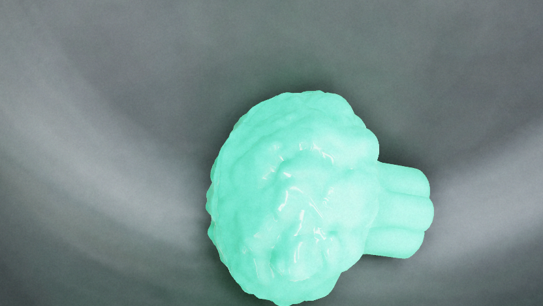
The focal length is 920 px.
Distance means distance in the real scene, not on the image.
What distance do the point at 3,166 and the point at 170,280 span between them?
0.057 metres

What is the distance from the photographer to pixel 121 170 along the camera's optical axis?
0.261m

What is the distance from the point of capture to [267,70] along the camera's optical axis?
24.9 centimetres

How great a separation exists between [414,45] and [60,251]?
11.1 centimetres

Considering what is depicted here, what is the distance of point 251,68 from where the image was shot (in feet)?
0.815

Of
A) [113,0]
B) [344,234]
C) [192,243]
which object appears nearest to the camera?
[344,234]

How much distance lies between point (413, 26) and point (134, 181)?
89 mm

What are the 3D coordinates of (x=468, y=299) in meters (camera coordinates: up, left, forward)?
(-0.041, -0.056, 0.262)

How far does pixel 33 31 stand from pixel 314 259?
0.317 feet

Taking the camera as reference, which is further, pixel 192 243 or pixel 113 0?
pixel 192 243

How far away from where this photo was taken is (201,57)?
0.246 meters

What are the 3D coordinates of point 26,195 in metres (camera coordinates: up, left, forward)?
(-0.011, 0.067, 0.248)

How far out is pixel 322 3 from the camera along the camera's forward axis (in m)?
0.239

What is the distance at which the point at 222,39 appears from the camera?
244 mm

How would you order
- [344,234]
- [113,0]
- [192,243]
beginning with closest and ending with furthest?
[344,234] → [113,0] → [192,243]

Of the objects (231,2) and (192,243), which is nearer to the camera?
(231,2)

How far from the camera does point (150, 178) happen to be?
263 millimetres

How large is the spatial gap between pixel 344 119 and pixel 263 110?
2.1cm

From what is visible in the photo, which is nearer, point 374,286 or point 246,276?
point 246,276

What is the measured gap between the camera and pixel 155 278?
26.0 centimetres

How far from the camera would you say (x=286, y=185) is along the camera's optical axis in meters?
0.213

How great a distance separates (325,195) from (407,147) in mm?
56

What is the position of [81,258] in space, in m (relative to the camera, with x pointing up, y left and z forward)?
(-0.029, 0.052, 0.251)
